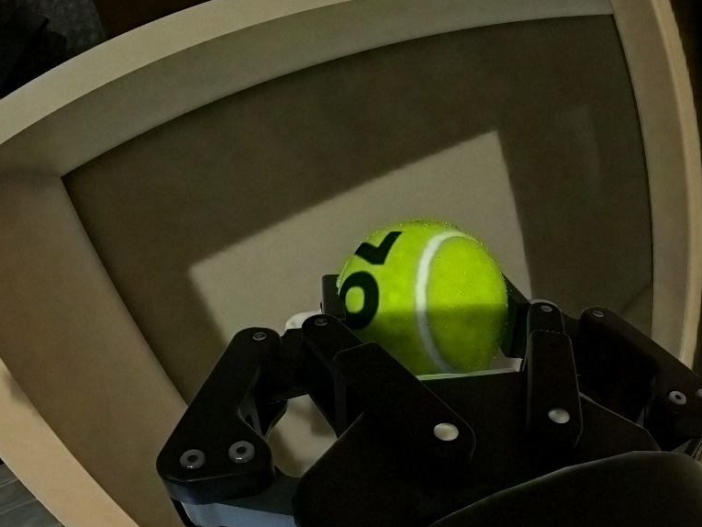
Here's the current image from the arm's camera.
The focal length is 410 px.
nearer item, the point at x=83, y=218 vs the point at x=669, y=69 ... the point at x=669, y=69
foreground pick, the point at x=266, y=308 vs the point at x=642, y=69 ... the point at x=642, y=69
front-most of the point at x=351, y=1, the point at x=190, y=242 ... the point at x=351, y=1
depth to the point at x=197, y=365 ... 21 cm
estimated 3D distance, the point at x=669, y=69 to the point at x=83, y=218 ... 25 cm
